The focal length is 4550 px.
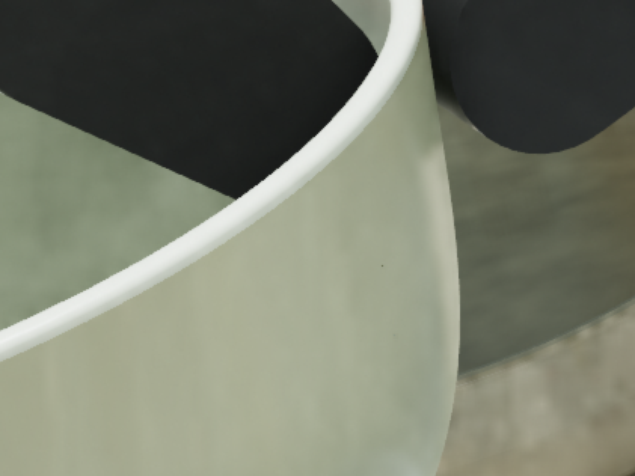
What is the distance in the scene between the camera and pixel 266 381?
49.3cm

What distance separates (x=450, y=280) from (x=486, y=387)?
0.171 meters

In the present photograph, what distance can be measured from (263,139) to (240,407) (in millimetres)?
54

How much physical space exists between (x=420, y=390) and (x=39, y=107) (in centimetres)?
5.5

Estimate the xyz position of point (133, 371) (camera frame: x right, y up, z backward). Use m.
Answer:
(-0.019, -0.014, -0.480)

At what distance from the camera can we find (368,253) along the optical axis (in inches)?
19.87

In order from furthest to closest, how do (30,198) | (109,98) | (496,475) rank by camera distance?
(496,475), (30,198), (109,98)

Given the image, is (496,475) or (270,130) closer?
(270,130)

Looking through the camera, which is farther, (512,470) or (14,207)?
(512,470)

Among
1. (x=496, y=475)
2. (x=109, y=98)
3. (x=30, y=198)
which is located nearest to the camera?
(x=109, y=98)

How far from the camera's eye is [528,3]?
21.35 inches

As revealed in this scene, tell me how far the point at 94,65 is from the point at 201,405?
5.6 cm

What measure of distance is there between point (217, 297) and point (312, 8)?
6.0cm

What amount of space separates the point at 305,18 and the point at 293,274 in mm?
50

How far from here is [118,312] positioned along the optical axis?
477 millimetres

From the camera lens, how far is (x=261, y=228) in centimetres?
48.7

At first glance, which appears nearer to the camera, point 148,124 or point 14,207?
point 148,124

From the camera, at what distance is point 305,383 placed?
1.632 ft

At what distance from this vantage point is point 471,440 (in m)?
0.703

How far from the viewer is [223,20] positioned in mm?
530

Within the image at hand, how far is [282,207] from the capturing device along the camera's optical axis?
489 millimetres

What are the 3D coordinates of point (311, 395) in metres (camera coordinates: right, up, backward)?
(-0.001, -0.017, -0.499)

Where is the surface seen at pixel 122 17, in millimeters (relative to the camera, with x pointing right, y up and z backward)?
(-22, 26, -526)
